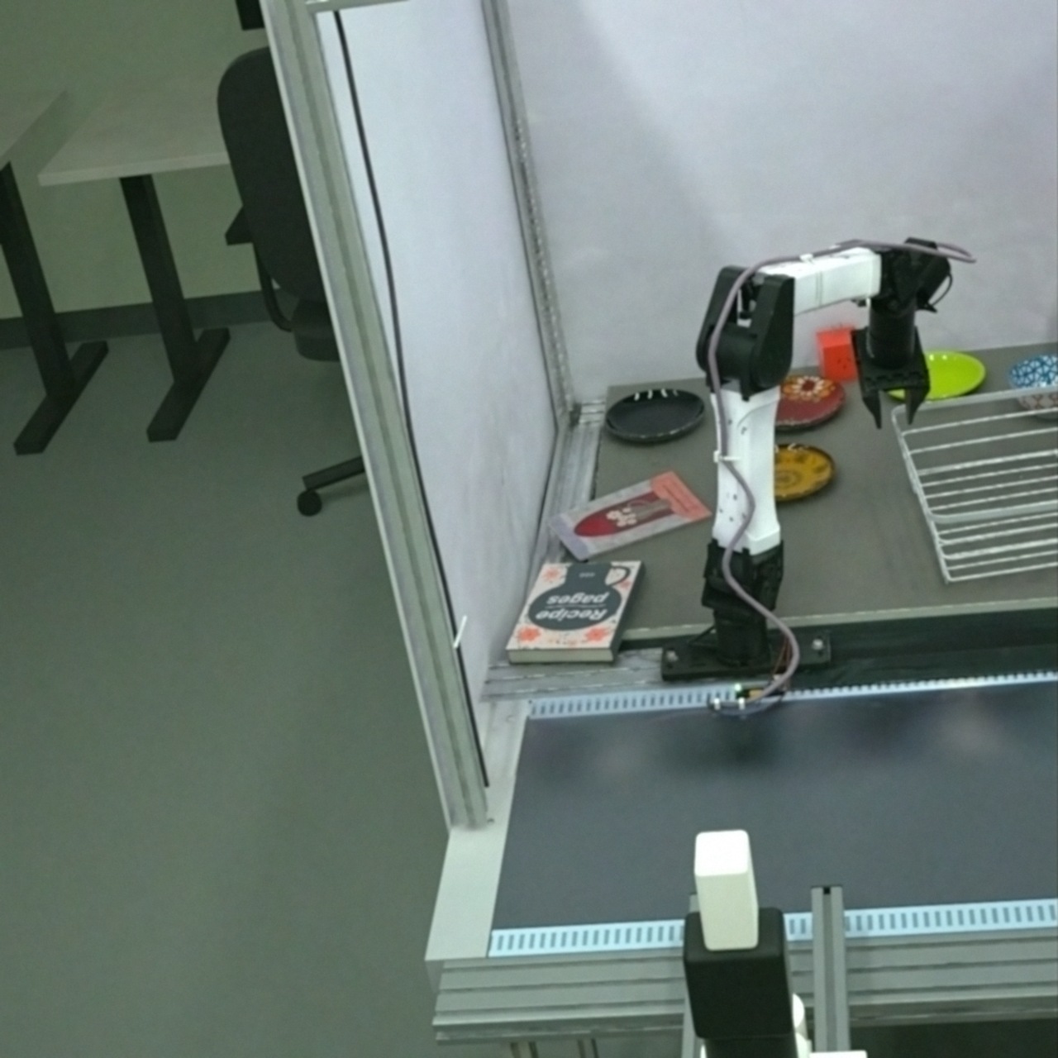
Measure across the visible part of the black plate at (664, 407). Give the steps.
Physical span ≈ 15.3 cm
Edge pixels: (605, 414), (705, 414)
Span in the image = 705 − 605 = 100 px
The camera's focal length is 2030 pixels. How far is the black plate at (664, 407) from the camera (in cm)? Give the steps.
Distance = focal length × physical span ÷ span in the image = 2030 × 15.3 ÷ 100 = 310.6 cm
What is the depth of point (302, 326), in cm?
427.1
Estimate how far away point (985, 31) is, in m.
2.807
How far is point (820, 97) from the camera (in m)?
2.879
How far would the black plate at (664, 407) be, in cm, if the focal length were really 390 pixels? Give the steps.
Distance = focal length × physical span ÷ span in the image = 390 × 15.3 ÷ 100 = 59.7 cm
